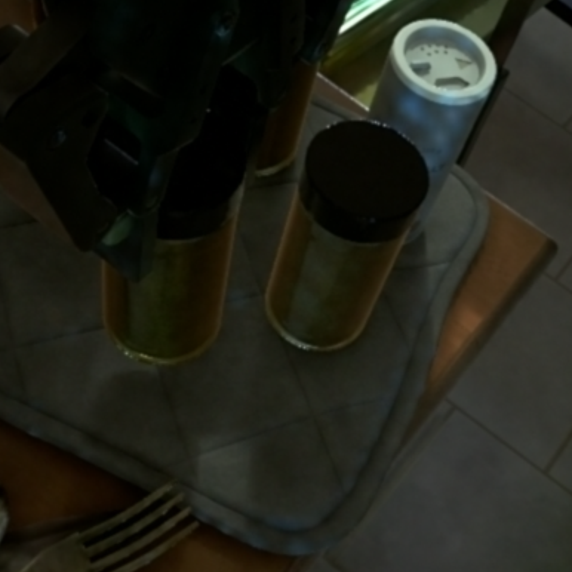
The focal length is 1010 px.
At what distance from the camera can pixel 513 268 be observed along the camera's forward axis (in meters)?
0.45

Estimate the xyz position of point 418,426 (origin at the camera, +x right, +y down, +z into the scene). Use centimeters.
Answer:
(5.5, 5.8, 41.0)

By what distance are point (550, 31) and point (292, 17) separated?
1.83 meters

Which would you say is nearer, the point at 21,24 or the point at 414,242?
the point at 414,242

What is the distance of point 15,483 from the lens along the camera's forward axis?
361mm

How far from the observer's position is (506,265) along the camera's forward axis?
0.45 metres

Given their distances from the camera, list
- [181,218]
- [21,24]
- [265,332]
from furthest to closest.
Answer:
1. [21,24]
2. [265,332]
3. [181,218]

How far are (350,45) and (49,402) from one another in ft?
1.31

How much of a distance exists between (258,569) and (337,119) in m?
0.22

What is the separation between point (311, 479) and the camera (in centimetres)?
37.4

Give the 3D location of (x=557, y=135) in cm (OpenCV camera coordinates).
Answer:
(48.9, -27.0, 180.7)

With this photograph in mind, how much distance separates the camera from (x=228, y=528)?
14.12 inches

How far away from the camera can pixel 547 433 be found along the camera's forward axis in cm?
145.0

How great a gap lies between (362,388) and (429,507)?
39.36 inches

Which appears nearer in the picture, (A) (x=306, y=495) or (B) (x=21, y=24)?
(A) (x=306, y=495)

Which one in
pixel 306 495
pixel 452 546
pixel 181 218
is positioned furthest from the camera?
pixel 452 546

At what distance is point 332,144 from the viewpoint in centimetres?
34.6

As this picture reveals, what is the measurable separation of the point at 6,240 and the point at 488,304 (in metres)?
0.20

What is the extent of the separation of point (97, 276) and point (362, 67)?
35.2 cm

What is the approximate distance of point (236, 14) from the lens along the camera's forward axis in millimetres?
233

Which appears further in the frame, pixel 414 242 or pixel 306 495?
pixel 414 242

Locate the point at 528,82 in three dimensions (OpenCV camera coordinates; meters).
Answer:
(0.450, -0.377, 1.872)

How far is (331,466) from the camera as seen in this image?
380mm
